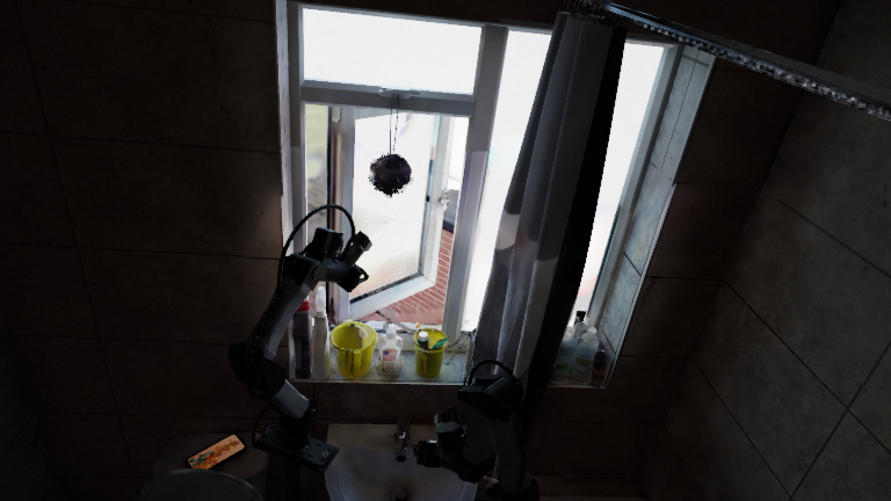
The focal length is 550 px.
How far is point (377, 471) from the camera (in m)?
1.78
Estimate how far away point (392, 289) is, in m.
2.02
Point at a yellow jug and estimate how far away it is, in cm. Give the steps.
Pixel: (355, 358)
Endpoints: (333, 349), (373, 349)
Apparent span = 373 - 333 = 40 px
Physical span ≈ 12.2 cm
Distance from the camera = focal length · physical span / apparent span = 550 · 12.2 / 40 = 167.8 cm
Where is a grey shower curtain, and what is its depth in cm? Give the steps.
Pixel: (528, 327)
Endpoints: (501, 217), (591, 237)
Apparent span = √((591 - 501)² + (237 - 217)²) = 92 px
Physical span ≈ 23.6 cm
Distance from the camera = focal length · physical span / apparent span = 550 · 23.6 / 92 = 141.1 cm
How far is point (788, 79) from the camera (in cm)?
55.2
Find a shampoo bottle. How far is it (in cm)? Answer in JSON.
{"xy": [577, 372], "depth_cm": 181.4}
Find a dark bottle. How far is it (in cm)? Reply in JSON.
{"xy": [301, 343], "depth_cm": 163.7}
